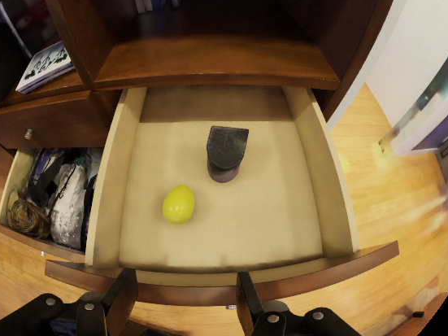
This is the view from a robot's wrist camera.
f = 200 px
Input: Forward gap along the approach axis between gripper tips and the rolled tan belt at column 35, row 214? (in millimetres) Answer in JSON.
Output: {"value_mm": 196}
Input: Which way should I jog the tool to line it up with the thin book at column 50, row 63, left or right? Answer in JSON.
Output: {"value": "left"}
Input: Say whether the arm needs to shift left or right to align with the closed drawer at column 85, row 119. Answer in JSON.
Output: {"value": "left"}
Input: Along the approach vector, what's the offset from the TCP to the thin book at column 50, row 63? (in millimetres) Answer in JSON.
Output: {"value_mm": 114}
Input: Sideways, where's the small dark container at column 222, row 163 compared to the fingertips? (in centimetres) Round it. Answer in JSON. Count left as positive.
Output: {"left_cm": -3}
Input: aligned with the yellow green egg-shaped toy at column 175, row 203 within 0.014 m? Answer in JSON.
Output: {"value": false}
